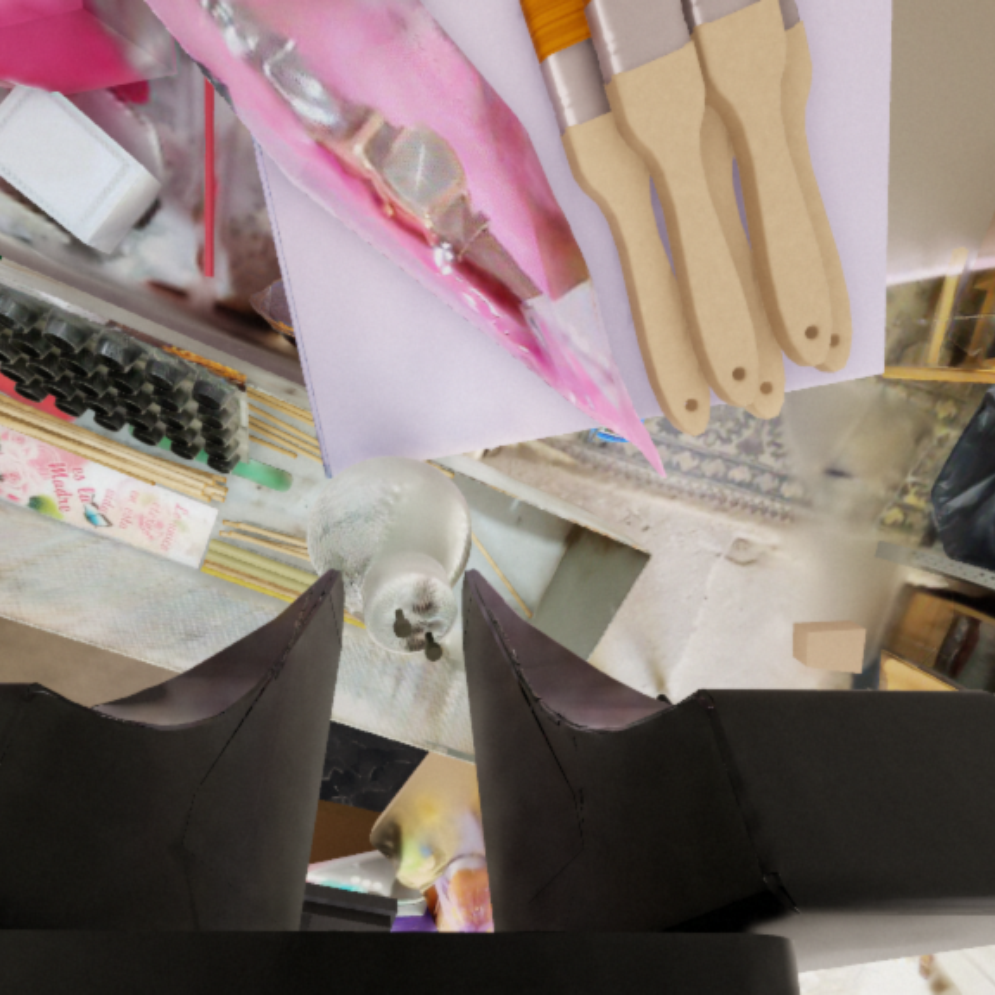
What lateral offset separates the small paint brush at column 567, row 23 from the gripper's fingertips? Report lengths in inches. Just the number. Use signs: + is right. 1.8
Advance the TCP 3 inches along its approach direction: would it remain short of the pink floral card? yes
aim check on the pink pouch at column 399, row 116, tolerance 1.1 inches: no
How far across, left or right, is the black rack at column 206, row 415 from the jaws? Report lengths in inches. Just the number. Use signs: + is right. -4.0
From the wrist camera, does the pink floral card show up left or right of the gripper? left
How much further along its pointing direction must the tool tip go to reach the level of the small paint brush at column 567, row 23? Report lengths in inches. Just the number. 5.3
